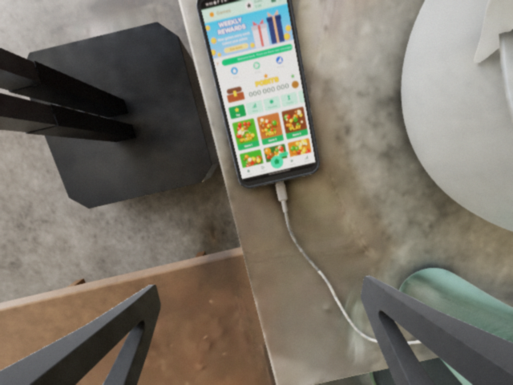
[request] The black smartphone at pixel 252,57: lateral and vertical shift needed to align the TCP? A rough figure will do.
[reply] 0.00 metres to the left, then 0.13 metres up.
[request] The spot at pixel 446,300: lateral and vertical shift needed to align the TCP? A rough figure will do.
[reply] 0.17 metres to the right, then 0.08 metres down.
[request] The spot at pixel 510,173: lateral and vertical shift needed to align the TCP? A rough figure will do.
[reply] 0.13 metres to the right, then 0.05 metres up.
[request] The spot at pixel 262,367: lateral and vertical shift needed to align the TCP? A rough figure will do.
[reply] 0.01 metres to the right, then 0.39 metres down.
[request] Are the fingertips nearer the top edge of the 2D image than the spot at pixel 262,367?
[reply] Yes.
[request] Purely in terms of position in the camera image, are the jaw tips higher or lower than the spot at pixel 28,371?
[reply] Higher.
